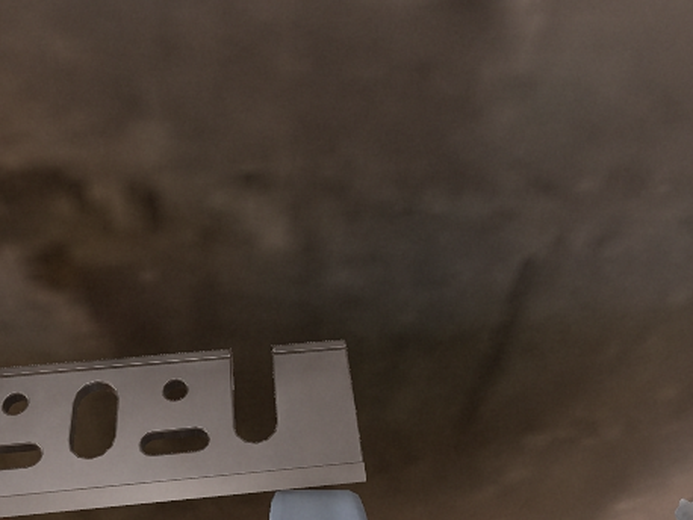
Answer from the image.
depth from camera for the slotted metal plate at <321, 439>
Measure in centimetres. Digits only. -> 13.2
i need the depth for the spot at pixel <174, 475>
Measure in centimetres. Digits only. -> 12.7
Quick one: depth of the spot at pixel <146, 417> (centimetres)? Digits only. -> 13.4
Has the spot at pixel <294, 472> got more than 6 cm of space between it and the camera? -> yep
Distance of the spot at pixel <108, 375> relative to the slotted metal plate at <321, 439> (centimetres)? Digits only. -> 4.2
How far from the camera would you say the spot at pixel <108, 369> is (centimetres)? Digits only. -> 14.0
